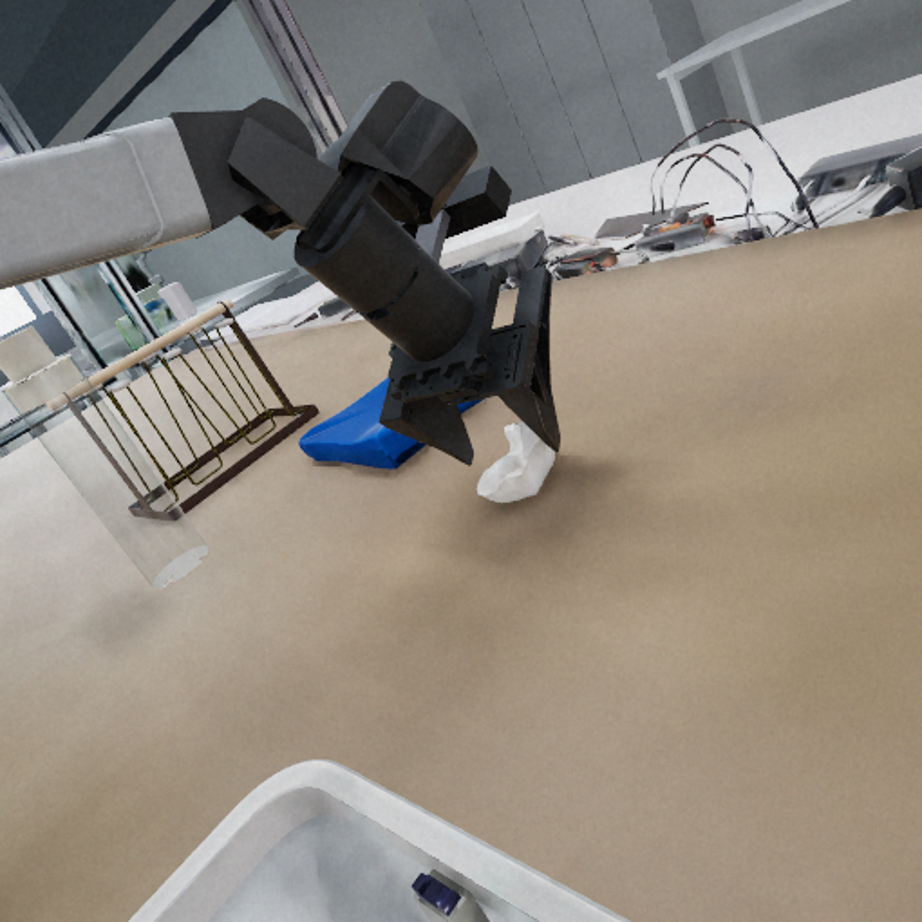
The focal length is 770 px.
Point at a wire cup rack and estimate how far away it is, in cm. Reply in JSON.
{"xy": [302, 411], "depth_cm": 100.5}
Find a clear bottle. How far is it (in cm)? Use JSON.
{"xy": [172, 543], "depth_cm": 68.6}
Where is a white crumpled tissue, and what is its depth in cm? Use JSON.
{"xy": [532, 451], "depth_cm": 53.5}
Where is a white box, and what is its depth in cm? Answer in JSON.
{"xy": [514, 237], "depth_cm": 125.9}
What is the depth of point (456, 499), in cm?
60.2
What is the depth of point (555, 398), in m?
0.696
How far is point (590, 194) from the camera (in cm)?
169.2
